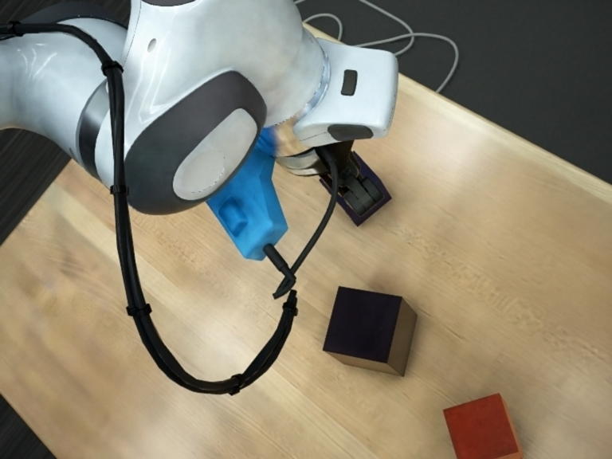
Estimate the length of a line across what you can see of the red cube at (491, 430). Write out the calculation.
Physical size ≈ 5.4 cm
Endpoints: (452, 442), (513, 424)
Size in the image = √((513 − 452)² + (442 − 424)²) = 64 px
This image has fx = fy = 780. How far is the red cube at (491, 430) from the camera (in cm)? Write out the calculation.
Distance from the camera = focal length × physical size ÷ size in the image = 780 × 5.4 ÷ 64 = 65.8 cm
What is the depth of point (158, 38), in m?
0.46
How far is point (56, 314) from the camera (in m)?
0.96
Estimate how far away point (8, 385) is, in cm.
95.0
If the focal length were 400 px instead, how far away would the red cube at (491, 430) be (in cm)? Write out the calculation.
Distance from the camera = focal length × physical size ÷ size in the image = 400 × 5.4 ÷ 64 = 33.8 cm
